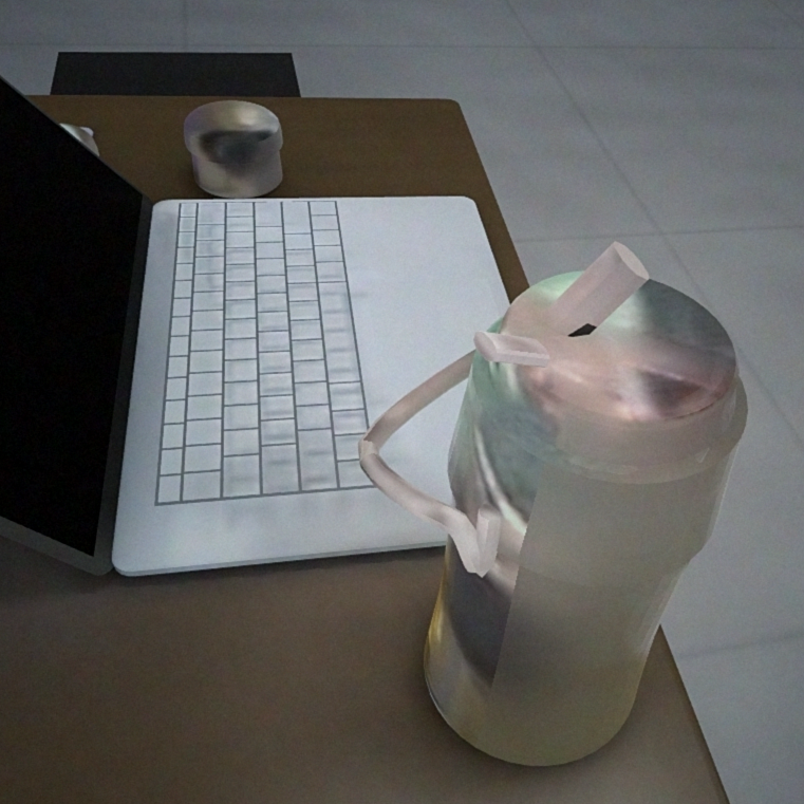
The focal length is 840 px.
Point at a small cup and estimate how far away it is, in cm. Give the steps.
Pixel: (245, 186)
Opposite edges: (194, 176), (281, 174)
Size in the image = √((281 - 194)² + (176 - 174)²) = 87 px
True size ≈ 6.4 cm
Distance = focal length × true size / size in the image = 840 × 6.4 / 87 = 61.8 cm
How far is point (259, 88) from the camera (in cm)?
94.1
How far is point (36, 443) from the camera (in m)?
0.392
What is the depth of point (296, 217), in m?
0.601
